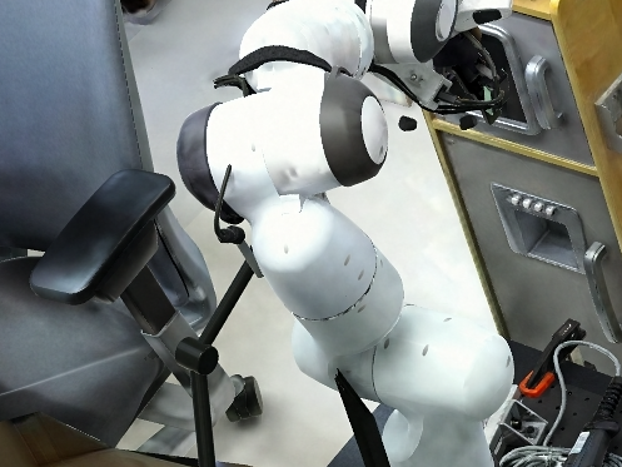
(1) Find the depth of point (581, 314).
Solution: 5.02 meters
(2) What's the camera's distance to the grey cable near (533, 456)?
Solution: 4.44 meters
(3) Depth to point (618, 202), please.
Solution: 4.79 meters
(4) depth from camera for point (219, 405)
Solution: 5.17 meters
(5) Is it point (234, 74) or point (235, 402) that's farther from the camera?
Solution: point (235, 402)
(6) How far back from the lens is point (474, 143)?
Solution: 4.89 meters
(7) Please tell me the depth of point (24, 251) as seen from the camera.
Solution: 5.47 meters
